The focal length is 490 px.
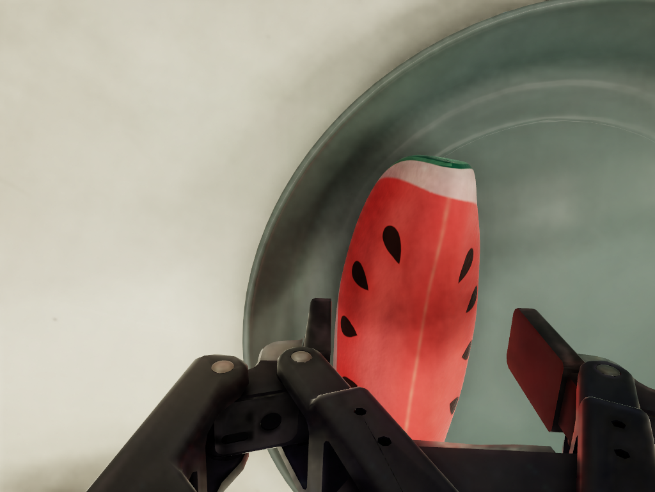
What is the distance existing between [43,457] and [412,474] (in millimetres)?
244

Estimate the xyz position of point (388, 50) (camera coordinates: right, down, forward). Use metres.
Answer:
(0.024, -0.076, 0.192)

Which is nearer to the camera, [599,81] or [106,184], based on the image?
[599,81]

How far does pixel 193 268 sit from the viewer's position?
219mm

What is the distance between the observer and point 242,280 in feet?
0.723

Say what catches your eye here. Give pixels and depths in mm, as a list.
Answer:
- red watermelon slice (401,241): 154 mm

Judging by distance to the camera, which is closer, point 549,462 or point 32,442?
point 549,462

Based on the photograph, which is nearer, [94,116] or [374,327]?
[374,327]

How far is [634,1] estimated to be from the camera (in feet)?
0.496

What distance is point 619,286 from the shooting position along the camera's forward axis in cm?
21.2

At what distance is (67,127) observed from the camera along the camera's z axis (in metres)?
0.202

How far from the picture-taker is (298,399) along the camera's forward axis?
106 millimetres

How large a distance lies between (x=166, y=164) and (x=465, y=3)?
0.440 feet

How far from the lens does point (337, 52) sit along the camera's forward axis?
192mm

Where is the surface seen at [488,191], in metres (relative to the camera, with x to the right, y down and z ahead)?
(0.065, -0.022, 0.200)

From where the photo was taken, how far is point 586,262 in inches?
8.21

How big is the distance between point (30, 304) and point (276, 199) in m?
0.124

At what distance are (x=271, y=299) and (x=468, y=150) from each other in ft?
0.322
